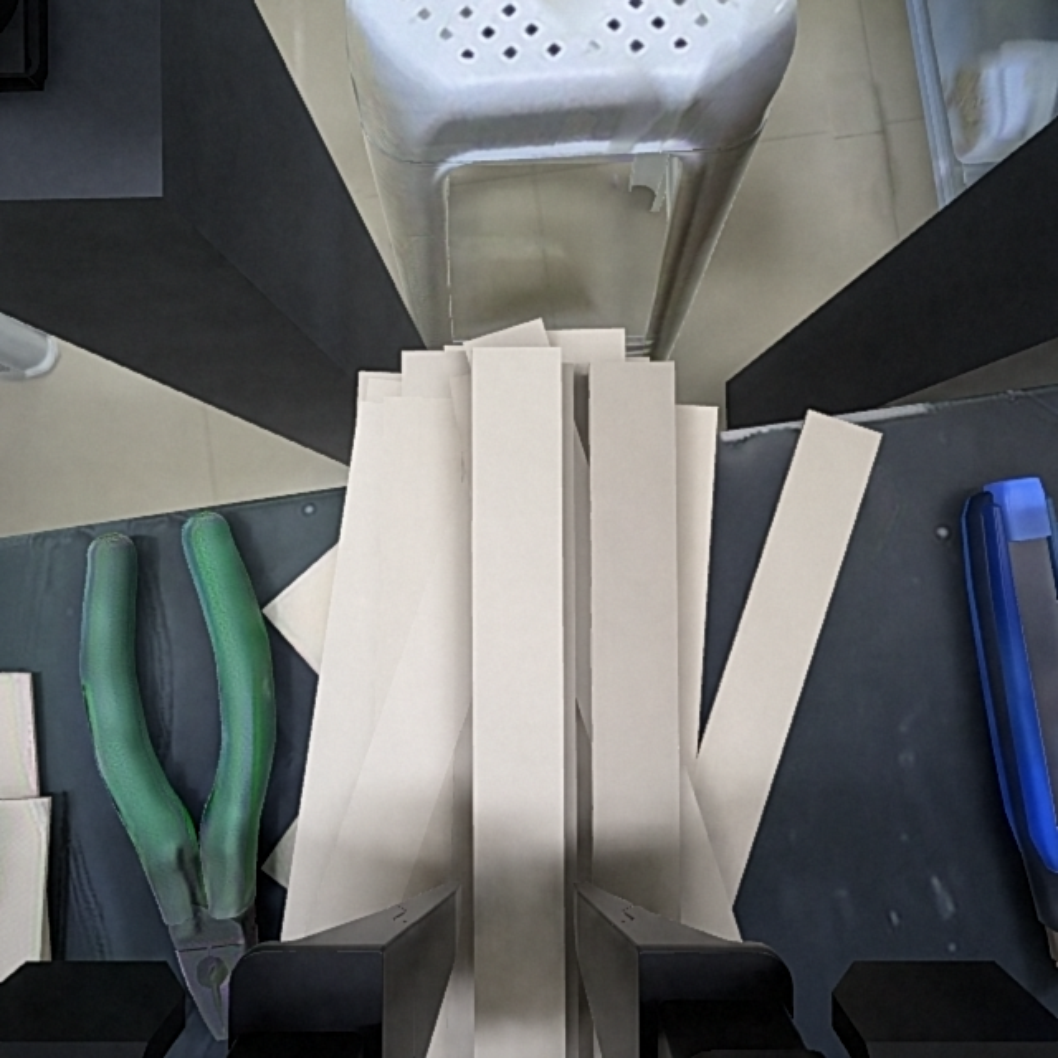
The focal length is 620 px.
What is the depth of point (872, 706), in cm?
21.3
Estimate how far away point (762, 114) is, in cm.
48.0
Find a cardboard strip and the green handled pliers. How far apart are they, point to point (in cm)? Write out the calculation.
Cardboard strip: at (625, 830), depth ≈ 19.0 cm
Green handled pliers: at (212, 933), depth ≈ 19.6 cm
Difference across the image ≈ 13.3 cm
Depth difference = 19.6 − 19.0 = 0.6 cm
Distance = √(difference across the image² + depth difference²) = √(13.3² + 0.6²) = 13.3 cm
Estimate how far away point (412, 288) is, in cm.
73.2
